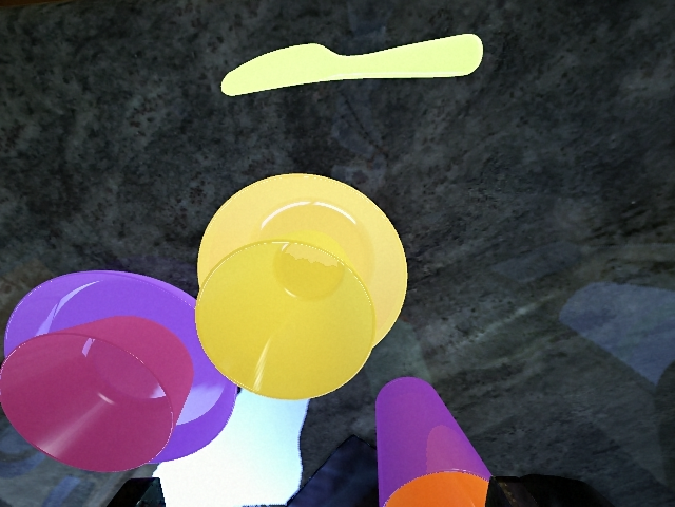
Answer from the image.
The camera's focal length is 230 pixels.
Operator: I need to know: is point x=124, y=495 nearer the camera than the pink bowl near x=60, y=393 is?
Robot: yes
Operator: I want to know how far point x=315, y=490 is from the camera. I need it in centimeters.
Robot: 25.1cm
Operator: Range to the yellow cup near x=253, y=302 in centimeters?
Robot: 14.4cm
